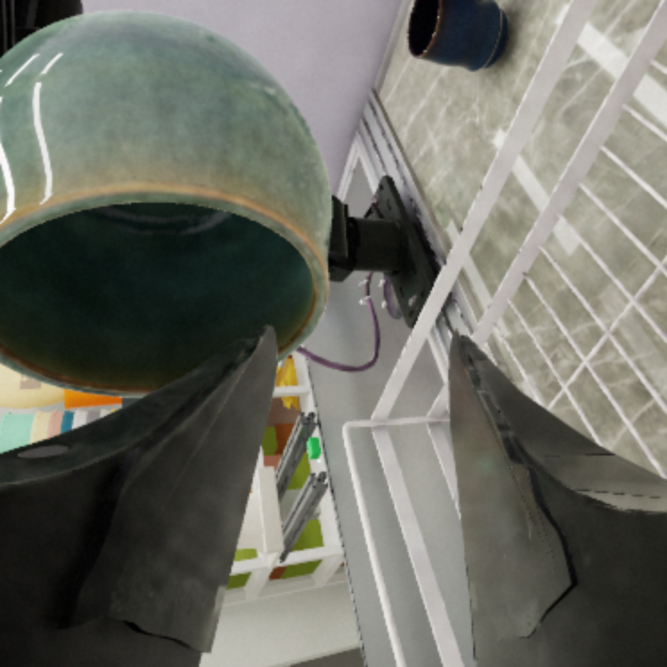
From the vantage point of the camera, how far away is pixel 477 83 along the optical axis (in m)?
0.512

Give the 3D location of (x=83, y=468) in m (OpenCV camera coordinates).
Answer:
(-0.029, 0.016, 0.068)

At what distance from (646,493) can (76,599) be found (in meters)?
0.066

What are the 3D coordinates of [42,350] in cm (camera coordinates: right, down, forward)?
(-8.4, 0.4, 16.7)

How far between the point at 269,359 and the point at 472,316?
16.36 inches

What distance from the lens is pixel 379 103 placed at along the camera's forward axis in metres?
0.755

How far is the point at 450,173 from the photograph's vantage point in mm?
564

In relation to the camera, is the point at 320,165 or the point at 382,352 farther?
the point at 382,352

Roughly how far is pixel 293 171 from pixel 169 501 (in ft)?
0.290

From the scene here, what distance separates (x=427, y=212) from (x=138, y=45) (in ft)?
1.693

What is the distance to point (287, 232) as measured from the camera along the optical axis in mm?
133

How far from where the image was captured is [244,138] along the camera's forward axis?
0.431ft

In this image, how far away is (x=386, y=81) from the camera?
728 millimetres

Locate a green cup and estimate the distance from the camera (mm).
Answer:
[119,237], 216 mm

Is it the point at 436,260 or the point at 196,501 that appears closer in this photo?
the point at 196,501

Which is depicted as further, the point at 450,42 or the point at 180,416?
the point at 450,42

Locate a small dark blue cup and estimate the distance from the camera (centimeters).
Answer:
(456, 40), 44.3 centimeters

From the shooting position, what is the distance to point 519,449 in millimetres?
80

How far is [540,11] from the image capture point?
16.55 inches
